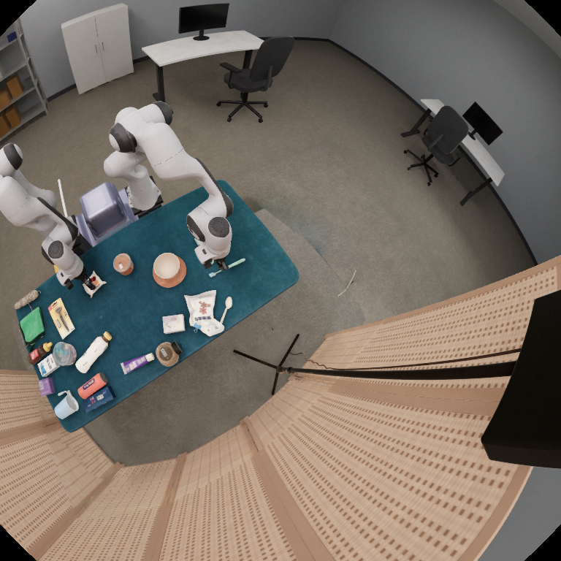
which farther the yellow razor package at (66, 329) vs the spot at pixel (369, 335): spot at pixel (369, 335)
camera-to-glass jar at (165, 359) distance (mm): 926
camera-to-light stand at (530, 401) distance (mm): 158
